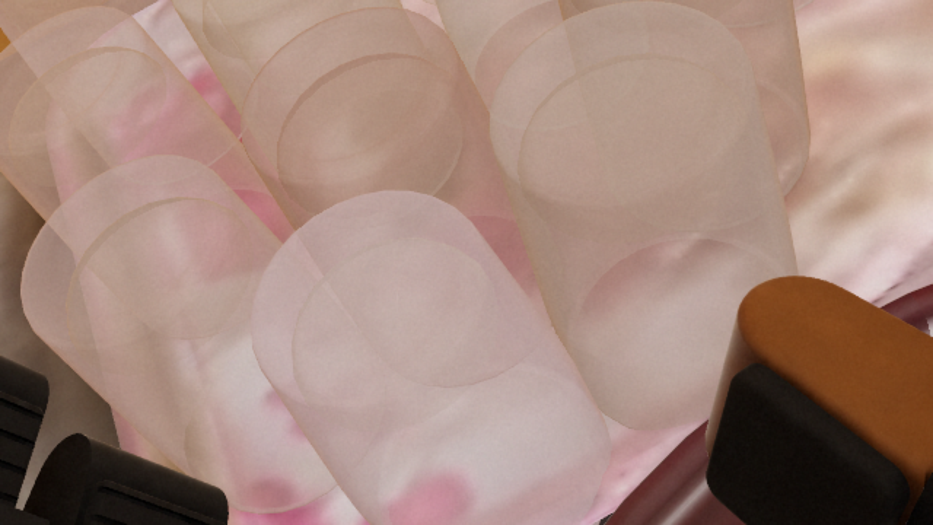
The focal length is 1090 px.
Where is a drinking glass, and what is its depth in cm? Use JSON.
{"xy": [400, 409], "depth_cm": 19.4}
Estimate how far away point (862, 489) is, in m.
0.108
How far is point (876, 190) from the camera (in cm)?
28.8
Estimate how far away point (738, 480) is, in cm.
12.5
